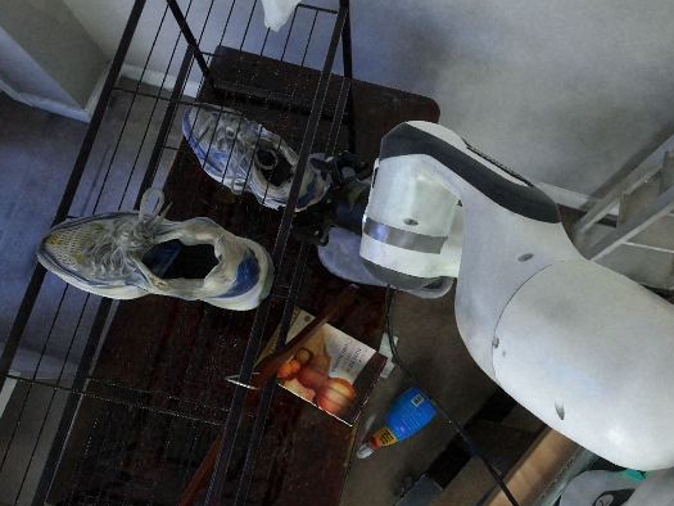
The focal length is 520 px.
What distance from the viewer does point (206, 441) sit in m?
0.93

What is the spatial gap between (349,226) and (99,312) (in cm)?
42.3

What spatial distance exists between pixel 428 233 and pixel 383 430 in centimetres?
119.2

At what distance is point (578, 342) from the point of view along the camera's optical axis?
0.28m

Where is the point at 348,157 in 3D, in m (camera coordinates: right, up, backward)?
(0.019, 0.143, -0.781)

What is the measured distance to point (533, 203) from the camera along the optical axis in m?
0.38

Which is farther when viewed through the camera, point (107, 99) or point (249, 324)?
point (249, 324)

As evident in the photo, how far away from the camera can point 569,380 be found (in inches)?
10.88

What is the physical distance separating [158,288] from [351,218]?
262 mm

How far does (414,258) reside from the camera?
548 mm

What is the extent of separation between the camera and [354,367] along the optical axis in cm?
91.4

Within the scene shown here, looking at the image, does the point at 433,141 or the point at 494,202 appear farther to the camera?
the point at 433,141

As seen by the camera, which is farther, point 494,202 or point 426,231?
point 426,231

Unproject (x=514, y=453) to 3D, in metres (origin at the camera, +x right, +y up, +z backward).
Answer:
(0.351, -0.398, -0.994)

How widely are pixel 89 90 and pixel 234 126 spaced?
4.415 feet

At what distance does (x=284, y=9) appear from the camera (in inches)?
28.85

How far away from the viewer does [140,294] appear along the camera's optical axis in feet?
2.17
